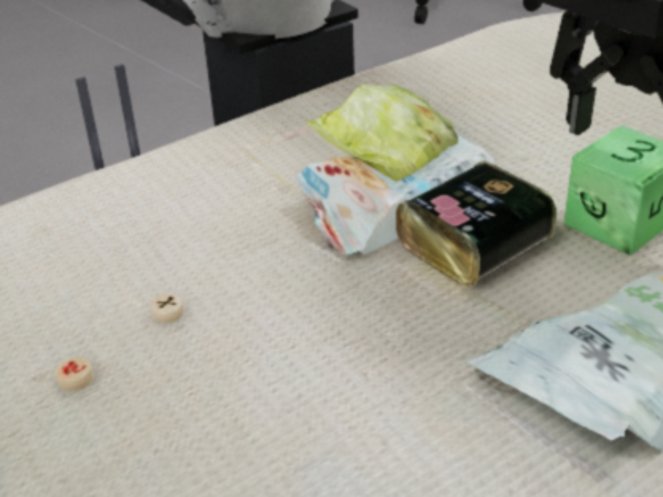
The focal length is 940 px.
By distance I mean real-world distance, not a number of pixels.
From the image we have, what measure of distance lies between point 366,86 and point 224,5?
0.36 metres

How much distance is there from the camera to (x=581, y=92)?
0.76 metres

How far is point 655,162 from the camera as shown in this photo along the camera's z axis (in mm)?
747

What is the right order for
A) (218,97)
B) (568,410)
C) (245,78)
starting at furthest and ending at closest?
(218,97), (245,78), (568,410)

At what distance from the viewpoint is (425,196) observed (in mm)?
759

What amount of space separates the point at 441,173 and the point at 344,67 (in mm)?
428

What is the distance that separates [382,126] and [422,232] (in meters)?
0.11

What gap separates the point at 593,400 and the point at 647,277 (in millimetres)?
153

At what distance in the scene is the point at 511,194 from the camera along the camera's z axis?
75.6 cm

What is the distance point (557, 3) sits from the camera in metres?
0.65

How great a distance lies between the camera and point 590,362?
2.054 feet

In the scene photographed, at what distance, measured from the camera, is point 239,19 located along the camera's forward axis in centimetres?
112.4

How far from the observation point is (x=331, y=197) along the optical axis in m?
0.79

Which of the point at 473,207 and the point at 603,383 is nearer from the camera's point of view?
the point at 603,383

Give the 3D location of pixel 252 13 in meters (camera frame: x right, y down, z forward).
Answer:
(-0.094, -0.280, 1.117)

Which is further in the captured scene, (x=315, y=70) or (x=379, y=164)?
(x=315, y=70)

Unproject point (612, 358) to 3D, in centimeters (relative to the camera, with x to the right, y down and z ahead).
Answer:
(18.7, 7.3, 62.8)
